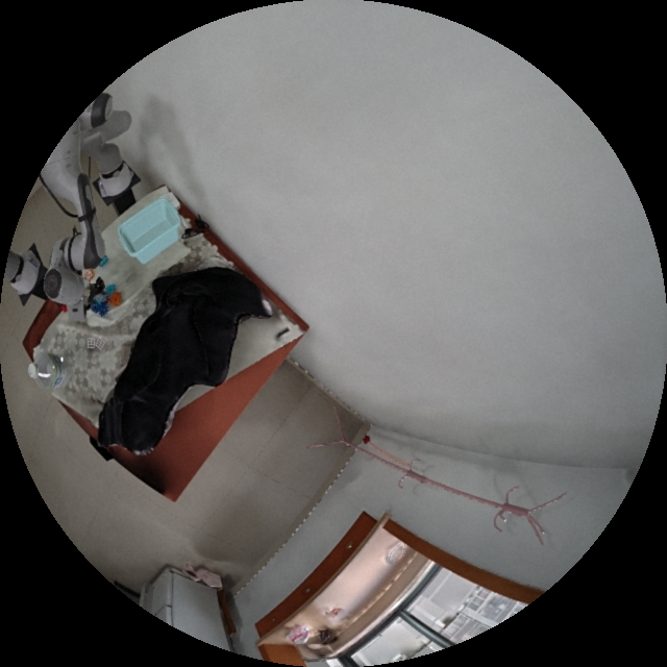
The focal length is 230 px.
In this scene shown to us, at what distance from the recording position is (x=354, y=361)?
98.2 centimetres

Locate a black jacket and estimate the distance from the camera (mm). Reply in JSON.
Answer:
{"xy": [163, 364], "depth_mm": 552}

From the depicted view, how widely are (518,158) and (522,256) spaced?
6.07 inches

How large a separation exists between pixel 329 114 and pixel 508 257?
37.0 centimetres

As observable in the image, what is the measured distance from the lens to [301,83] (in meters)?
0.215

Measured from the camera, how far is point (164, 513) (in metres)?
1.050

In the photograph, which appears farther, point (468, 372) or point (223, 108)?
point (468, 372)

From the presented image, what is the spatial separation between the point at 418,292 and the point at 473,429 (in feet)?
2.441

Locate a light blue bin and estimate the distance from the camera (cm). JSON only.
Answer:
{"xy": [144, 239], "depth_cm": 65.4}

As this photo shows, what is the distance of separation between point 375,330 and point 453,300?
30.2 centimetres

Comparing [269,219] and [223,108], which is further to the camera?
[269,219]

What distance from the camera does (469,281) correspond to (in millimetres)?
368

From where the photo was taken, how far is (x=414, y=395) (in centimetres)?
89.7

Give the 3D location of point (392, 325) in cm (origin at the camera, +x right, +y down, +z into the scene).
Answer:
(16.3, -2.2, 62.5)

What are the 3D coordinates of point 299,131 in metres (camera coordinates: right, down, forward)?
(-0.062, -0.368, 0.304)

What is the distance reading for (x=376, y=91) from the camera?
189 millimetres

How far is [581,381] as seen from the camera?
0.990ft

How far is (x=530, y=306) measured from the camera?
308mm

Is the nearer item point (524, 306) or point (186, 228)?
point (524, 306)
